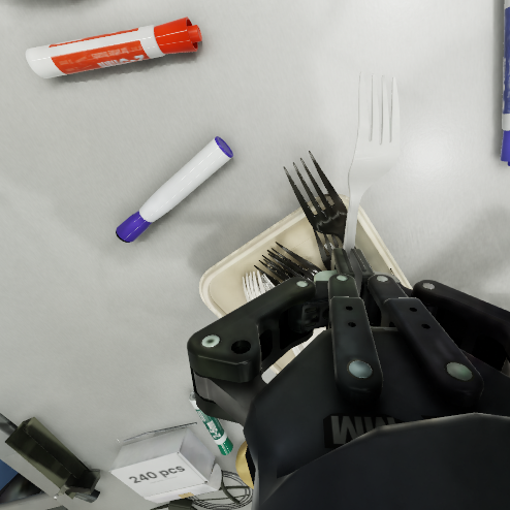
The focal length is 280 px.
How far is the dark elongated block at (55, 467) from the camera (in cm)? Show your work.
Physical size ≈ 14.5 cm
Edges: (13, 431), (87, 494)
Size in the image = √((87 − 13)² + (494 − 431)²) = 97 px
Depth = focal length × physical size ÷ size in the image = 280 × 14.5 ÷ 97 = 41.9 cm
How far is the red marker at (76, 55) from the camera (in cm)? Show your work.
Physical size ≈ 9.1 cm
Edges: (29, 65), (155, 40)
Size in the image = √((155 − 29)² + (65 − 40)²) = 128 px
Depth = focal length × physical size ÷ size in the image = 280 × 9.1 ÷ 128 = 19.9 cm
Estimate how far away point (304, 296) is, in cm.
11.6
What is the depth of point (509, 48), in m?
0.192
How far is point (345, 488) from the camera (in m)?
0.038
